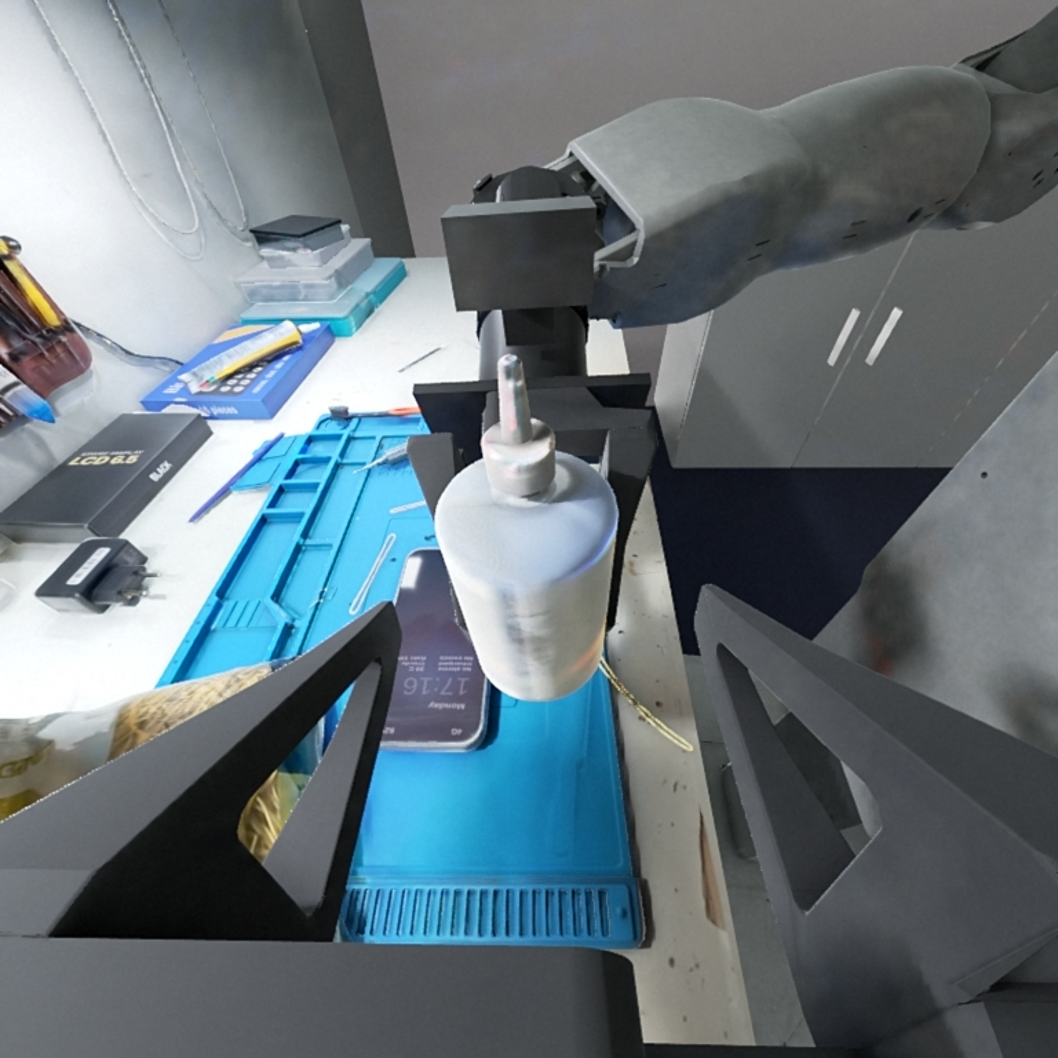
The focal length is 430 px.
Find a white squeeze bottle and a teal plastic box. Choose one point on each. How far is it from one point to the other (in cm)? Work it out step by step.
White squeeze bottle: pixel (536, 641), depth ≈ 14.4 cm
Teal plastic box: pixel (346, 314), depth ≈ 63.5 cm
Difference in the image plane ≈ 44.6 cm
Depth difference = 63.5 - 14.4 = 49.1 cm
Distance = √(difference in the image plane² + depth difference²) = √(44.6² + 49.1²) = 66.3 cm
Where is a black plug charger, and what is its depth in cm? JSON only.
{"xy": [121, 576], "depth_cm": 33.2}
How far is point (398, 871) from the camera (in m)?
0.218
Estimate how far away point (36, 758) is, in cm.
20.6
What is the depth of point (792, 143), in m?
0.246
